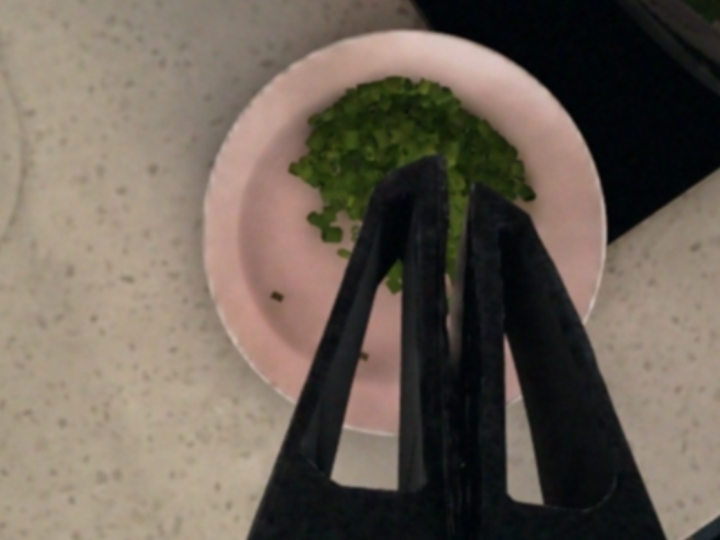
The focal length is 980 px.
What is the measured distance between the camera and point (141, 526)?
327mm

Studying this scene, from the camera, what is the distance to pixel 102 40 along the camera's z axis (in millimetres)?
320

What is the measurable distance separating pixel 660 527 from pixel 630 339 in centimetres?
27.5

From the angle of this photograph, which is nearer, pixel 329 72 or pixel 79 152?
pixel 329 72

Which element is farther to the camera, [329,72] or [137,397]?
[137,397]

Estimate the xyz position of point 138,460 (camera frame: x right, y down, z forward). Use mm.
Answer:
(-74, 64, 326)

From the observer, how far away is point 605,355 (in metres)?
0.34

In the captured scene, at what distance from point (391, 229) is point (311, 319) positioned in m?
0.22

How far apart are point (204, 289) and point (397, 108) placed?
0.289ft

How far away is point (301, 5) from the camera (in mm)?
327

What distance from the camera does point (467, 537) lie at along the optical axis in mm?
75

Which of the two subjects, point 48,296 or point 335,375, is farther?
point 48,296

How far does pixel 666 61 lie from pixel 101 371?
21.7 centimetres

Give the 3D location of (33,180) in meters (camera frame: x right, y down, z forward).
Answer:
(-0.109, -0.030, 0.319)

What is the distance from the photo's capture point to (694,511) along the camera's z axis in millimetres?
348

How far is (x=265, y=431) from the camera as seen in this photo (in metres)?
0.33

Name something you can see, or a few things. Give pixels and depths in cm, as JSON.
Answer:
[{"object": "pink bowl", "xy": [280, 269], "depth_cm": 32.7}]

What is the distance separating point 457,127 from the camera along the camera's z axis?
12.89 inches
